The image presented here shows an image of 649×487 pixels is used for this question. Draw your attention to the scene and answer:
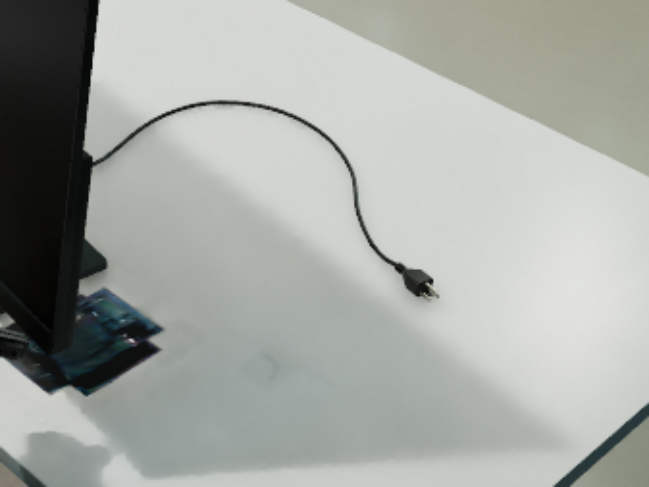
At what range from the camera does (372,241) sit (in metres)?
1.63

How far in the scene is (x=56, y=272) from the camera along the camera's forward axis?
1.20 meters

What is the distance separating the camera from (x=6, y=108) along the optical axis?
1213 mm

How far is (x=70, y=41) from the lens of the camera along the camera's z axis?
3.640ft

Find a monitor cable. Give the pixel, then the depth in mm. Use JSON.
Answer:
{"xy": [416, 285], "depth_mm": 1543}

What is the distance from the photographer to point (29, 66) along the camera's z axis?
1.17 meters

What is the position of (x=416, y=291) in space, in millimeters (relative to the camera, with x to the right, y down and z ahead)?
(104, 54, 1547)

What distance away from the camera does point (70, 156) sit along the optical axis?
3.759 feet

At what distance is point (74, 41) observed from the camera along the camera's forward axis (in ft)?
3.62

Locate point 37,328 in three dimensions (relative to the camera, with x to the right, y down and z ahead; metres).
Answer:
(-0.263, 0.078, 1.245)

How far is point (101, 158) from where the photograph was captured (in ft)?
5.73
